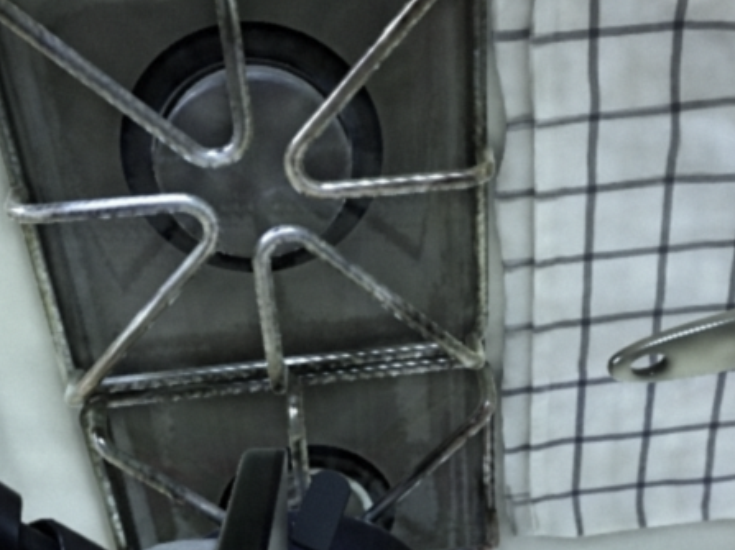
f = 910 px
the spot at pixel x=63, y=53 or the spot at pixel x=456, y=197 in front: The spot at pixel x=63, y=53
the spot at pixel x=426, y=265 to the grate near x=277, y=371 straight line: 10.0cm
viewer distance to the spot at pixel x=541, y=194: 43.7cm
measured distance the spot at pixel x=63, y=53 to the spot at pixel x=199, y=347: 17.9cm
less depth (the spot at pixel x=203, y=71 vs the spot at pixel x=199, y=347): The spot at pixel x=203, y=71
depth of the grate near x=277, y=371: 43.3cm
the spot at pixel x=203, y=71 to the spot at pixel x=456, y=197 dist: 13.3cm
